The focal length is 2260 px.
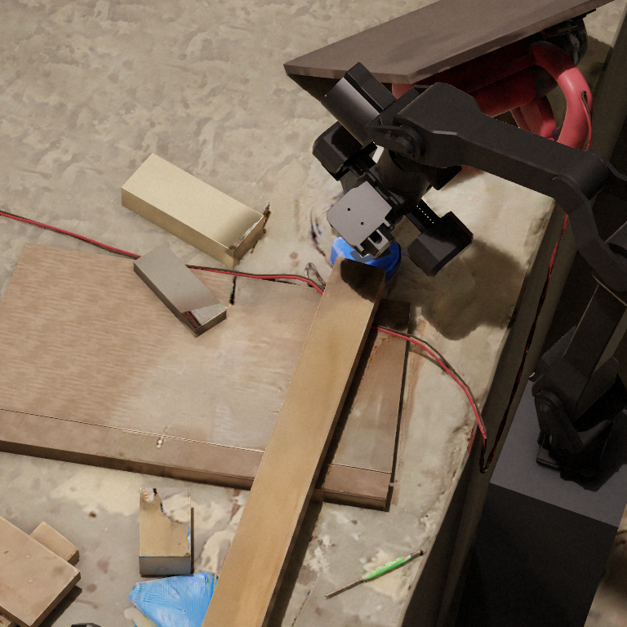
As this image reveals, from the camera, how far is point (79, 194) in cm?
251.9

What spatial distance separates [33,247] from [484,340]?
498 mm

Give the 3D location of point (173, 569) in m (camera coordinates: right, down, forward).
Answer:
(-0.139, 0.255, 2.251)

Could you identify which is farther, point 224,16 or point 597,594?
point 597,594

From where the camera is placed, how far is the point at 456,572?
296.8 centimetres

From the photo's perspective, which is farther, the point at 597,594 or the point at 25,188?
the point at 597,594

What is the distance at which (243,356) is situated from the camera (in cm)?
238.8

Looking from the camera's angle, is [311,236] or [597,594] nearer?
[311,236]

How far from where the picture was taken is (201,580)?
88.91 inches

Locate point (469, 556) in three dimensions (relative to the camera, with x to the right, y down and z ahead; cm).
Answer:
(21.6, 33.8, 314.6)

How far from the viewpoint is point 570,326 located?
3.39 meters

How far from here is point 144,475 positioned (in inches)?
91.50

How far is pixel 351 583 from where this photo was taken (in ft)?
7.42

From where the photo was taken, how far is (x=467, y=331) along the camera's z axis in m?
2.45

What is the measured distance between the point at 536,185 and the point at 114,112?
2.213 feet

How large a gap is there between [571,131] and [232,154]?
0.38 meters

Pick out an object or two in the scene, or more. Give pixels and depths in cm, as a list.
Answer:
- brown wooden board [224, 472]: 230.3 cm
- pale rectangular block [229, 236]: 245.6 cm
- short wooden block [157, 512]: 225.7 cm
- grey rectangular block [201, 309]: 239.6 cm
- long light wooden plank [250, 552]: 220.7 cm

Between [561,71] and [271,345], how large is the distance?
1.438ft
